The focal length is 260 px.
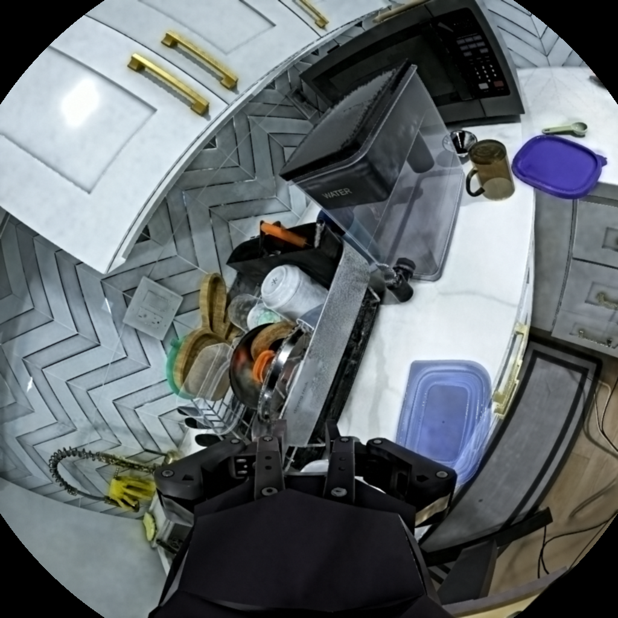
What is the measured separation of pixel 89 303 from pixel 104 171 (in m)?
0.403

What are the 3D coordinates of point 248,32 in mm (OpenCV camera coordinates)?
(-106, -483, 247)

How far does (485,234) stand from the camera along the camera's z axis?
0.328 meters

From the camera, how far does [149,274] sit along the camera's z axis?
21.46 inches

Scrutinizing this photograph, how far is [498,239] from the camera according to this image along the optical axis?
1.010 ft

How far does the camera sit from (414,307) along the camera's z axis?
0.372m

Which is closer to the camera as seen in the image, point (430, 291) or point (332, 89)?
point (430, 291)

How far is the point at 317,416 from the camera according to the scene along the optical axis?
320mm

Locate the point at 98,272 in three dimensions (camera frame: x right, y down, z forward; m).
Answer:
(-0.505, -0.088, 0.463)

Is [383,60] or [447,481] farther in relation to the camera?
[383,60]

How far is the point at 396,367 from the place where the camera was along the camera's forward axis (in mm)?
349

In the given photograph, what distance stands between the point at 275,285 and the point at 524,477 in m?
1.201

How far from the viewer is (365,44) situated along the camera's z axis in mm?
353

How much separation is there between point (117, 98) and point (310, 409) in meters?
0.502

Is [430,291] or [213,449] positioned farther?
[430,291]

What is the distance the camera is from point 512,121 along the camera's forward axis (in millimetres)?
344

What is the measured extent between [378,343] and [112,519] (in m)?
1.123
